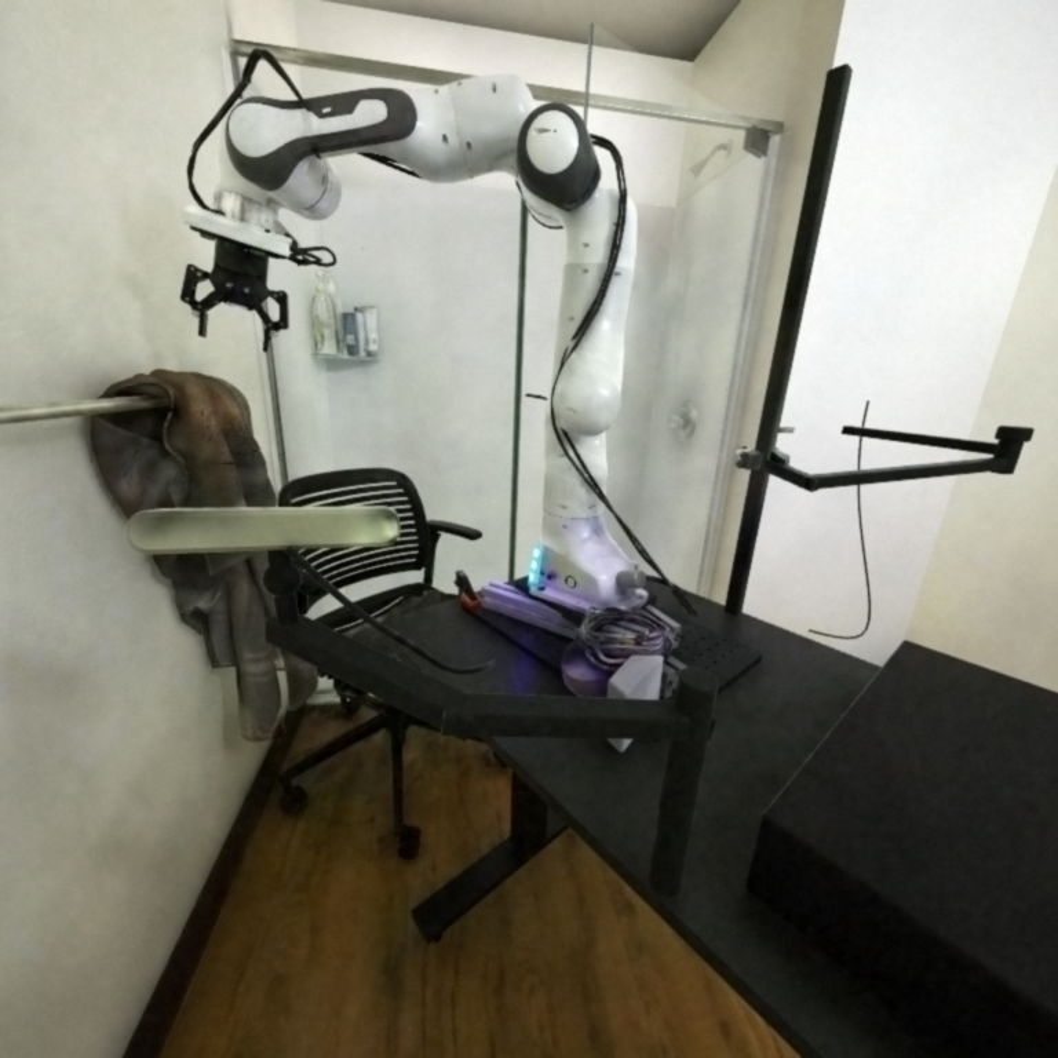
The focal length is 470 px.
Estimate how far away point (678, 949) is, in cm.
103.4
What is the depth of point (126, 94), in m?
0.79
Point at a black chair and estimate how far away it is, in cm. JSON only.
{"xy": [423, 533], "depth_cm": 151.8}
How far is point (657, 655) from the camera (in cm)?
64.9
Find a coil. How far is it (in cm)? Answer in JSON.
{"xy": [591, 620], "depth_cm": 72.4}
